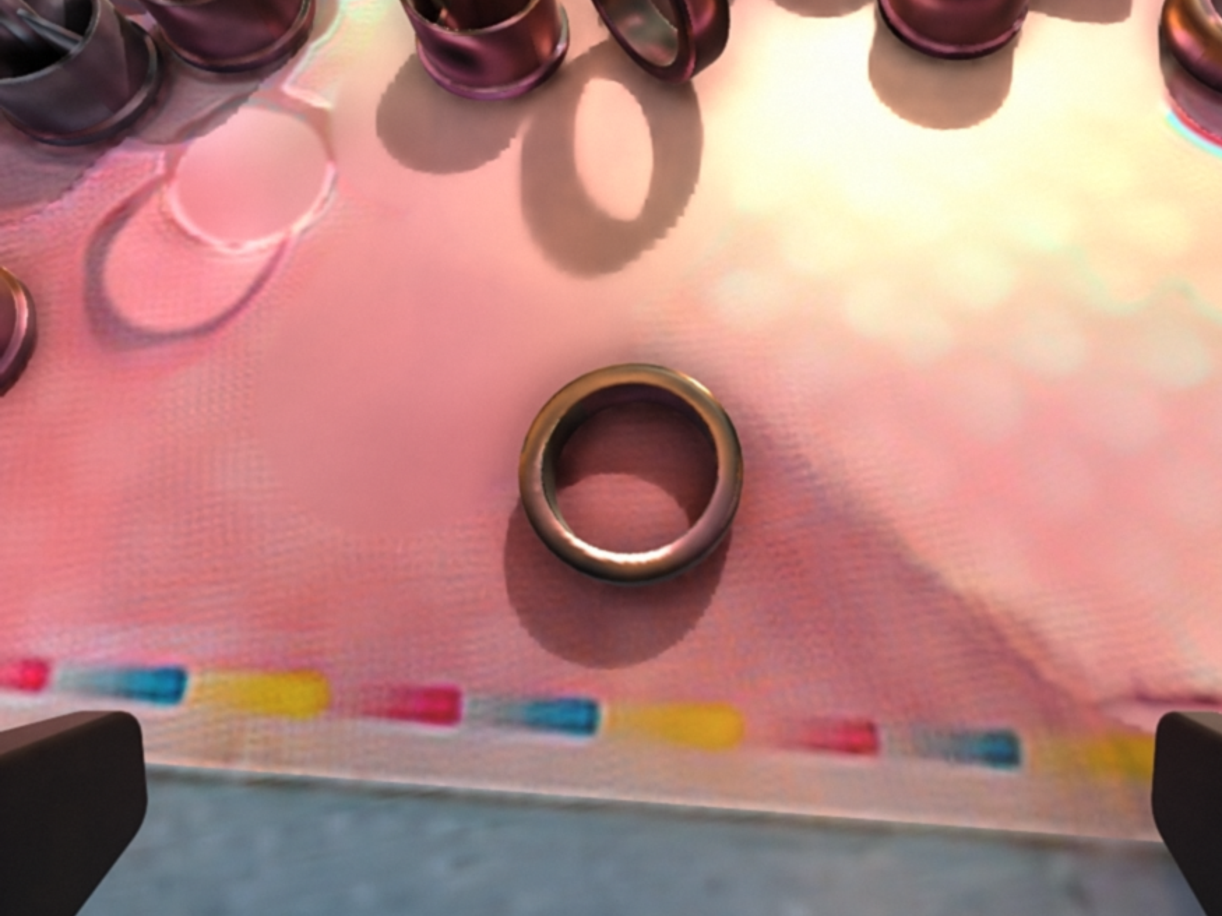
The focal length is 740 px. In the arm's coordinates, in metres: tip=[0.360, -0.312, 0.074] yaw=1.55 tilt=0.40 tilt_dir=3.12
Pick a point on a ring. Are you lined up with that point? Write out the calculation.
Ring: pixel (692, 48)
Going straight down, the gripper lands at: (674, 727)
Error right in the picture: about 0.002 m
Error up in the picture: about 0.103 m
Picture right, in the arm's axes = (cos(yaw), sin(yaw)) = (cos(1.55), sin(1.55)) = (0.021, 1.000)
Picture up, in the arm's axes = (-sin(yaw), cos(yaw)) = (-1.000, 0.021)
Move = error right * picture right + error up * picture up = 0.002 * (0.021, 1.000) + 0.103 * (-1.000, 0.021) = (-0.103, 0.004) m
Goal = tip + move = (0.360, -0.312) + (-0.103, 0.004) = (0.257, -0.308) m
Length of the move = sqrt((-0.103)^2 + 0.004^2) = 0.103 m
Lined up (within 0.02 m)? 0.103 >= 0.02, so no
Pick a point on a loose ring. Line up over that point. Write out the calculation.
Loose ring: pixel (557, 416)
Going straight down, the gripper lands at: (674, 727)
Error right in the picture: about -0.018 m
Error up in the picture: about 0.044 m
Picture right, in the arm's axes = (cos(yaw), sin(yaw)) = (cos(1.55), sin(1.55)) = (0.021, 1.000)
Picture up, in the arm's axes = (-sin(yaw), cos(yaw)) = (-1.000, 0.021)
Move = error right * picture right + error up * picture up = -0.018 * (0.021, 1.000) + 0.044 * (-1.000, 0.021) = (-0.044, -0.017) m
Goal = tip + move = (0.360, -0.312) + (-0.044, -0.017) = (0.316, -0.329) m
Length of the move = sqrt((-0.044)^2 + (-0.017)^2) = 0.047 m
Lined up before moving (within 0.02 m)? 0.047 >= 0.02, so no
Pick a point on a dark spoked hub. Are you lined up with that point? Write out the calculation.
Dark spoked hub: pixel (94, 77)
Going straight down, the gripper lands at: (674, 727)
Error right in the picture: about -0.099 m
Error up in the picture: about 0.104 m
Picture right, in the arm's axes = (cos(yaw), sin(yaw)) = (cos(1.55), sin(1.55)) = (0.021, 1.000)
Picture up, in the arm's axes = (-sin(yaw), cos(yaw)) = (-1.000, 0.021)
Move = error right * picture right + error up * picture up = -0.099 * (0.021, 1.000) + 0.104 * (-1.000, 0.021) = (-0.106, -0.097) m
Goal = tip + move = (0.360, -0.312) + (-0.106, -0.097) = (0.254, -0.409) m
Length of the move = sqrt((-0.106)^2 + (-0.097)^2) = 0.144 m
Lined up (within 0.02 m)? 0.144 >= 0.02, so no
